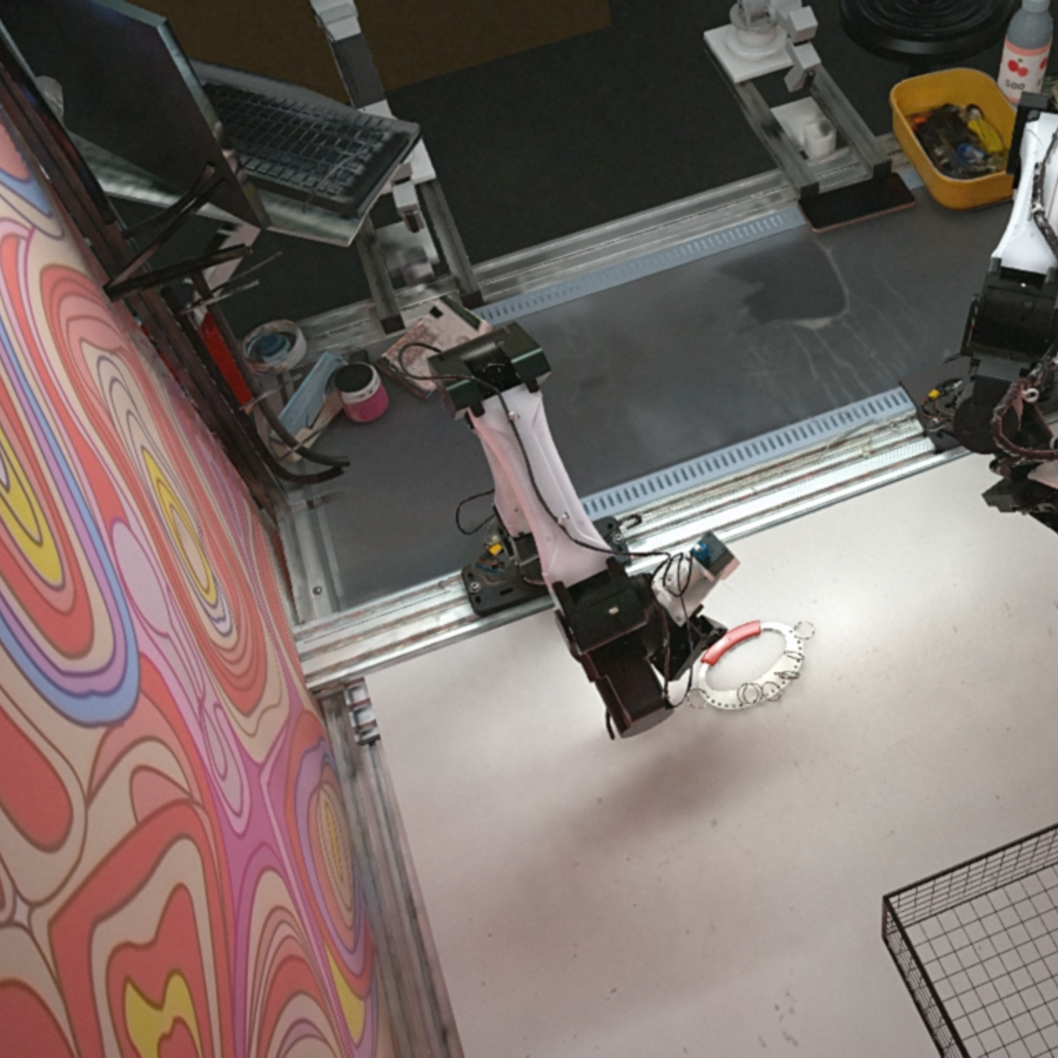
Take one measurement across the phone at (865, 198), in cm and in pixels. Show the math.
True size ≈ 16.6 cm
Edge pixels: (803, 217), (907, 187)
Size in the image = √((907 − 803)² + (217 − 187)²) = 108 px
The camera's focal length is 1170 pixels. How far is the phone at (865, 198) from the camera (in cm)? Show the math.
Distance = focal length × true size / size in the image = 1170 × 16.6 / 108 = 179.8 cm
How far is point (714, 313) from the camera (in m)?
1.640
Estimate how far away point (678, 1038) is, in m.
1.120
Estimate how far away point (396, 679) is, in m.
1.357
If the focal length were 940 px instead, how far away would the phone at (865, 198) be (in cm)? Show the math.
Distance = focal length × true size / size in the image = 940 × 16.6 / 108 = 144.5 cm
